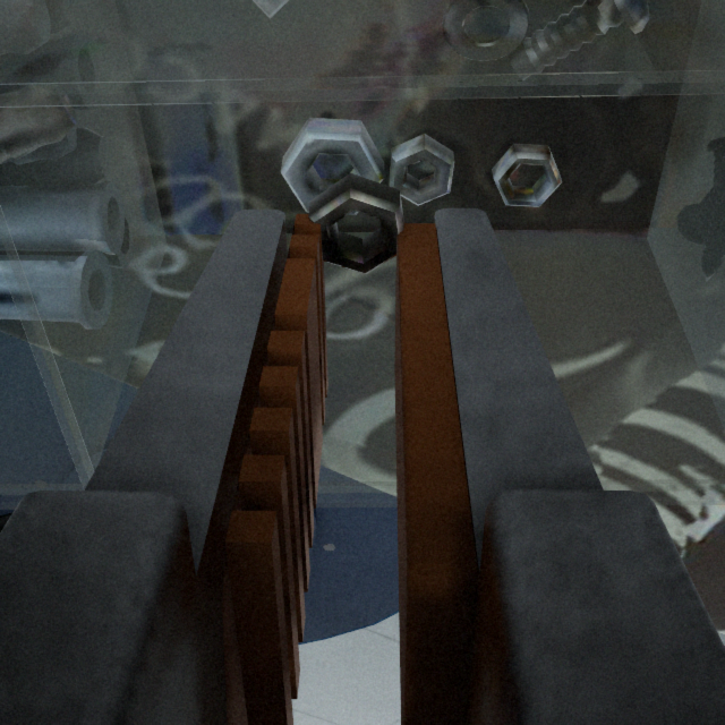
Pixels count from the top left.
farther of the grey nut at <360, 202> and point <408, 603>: the grey nut at <360, 202>
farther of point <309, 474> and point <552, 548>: point <309, 474>
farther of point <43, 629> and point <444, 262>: point <444, 262>
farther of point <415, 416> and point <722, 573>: point <722, 573>
